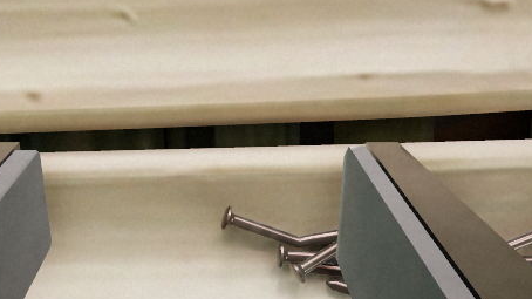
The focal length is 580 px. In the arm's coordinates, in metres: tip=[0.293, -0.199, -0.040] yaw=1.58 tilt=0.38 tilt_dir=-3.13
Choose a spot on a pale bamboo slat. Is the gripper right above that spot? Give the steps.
Pale bamboo slat: at (2, 54)
Where the gripper would land: (195, 193)
Offset right in the image ~ -0.032 m
Offset up in the image ~ 0.023 m
Image right, in the arm's axes = (cos(yaw), sin(yaw)) = (cos(1.58), sin(1.58)) = (-0.009, 1.000)
Image up, in the arm's axes = (-sin(yaw), cos(yaw)) = (-1.000, -0.009)
Move = offset right * image right + offset up * image up = -0.032 * (-0.009, 1.000) + 0.023 * (-1.000, -0.009) = (-0.023, -0.032) m
Target = tip + move = (0.293, -0.199) + (-0.023, -0.032) = (0.270, -0.231) m
Distance to move = sqrt((-0.023)**2 + (-0.032)**2) = 0.039 m
Lined up (within 0.02 m)? 0.039 >= 0.02, so no
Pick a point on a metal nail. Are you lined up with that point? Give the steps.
Metal nail: at (307, 267)
Where the gripper would land: (195, 193)
Offset right in the image ~ 0.019 m
Offset up in the image ~ -0.011 m
Image right, in the arm's axes = (cos(yaw), sin(yaw)) = (cos(1.58), sin(1.58)) = (-0.009, 1.000)
Image up, in the arm's axes = (-sin(yaw), cos(yaw)) = (-1.000, -0.009)
Move = offset right * image right + offset up * image up = 0.019 * (-0.009, 1.000) + (-0.011) * (-1.000, -0.009) = (0.011, 0.019) m
Target = tip + move = (0.293, -0.199) + (0.011, 0.019) = (0.304, -0.180) m
Distance to move = sqrt(0.011**2 + 0.019**2) = 0.022 m
Lined up (within 0.02 m)? 0.022 >= 0.02, so no
